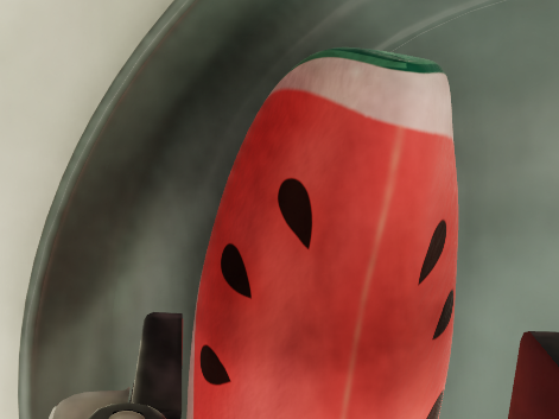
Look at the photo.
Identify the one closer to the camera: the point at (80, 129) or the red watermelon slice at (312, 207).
Should be the red watermelon slice at (312, 207).
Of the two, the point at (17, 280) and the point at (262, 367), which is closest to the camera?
The point at (262, 367) is closest.
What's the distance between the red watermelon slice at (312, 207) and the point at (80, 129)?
Just about 7.4 cm.
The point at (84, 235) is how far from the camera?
Somewhere near 18.6 cm.
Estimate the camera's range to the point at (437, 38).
20.1 cm from the camera.
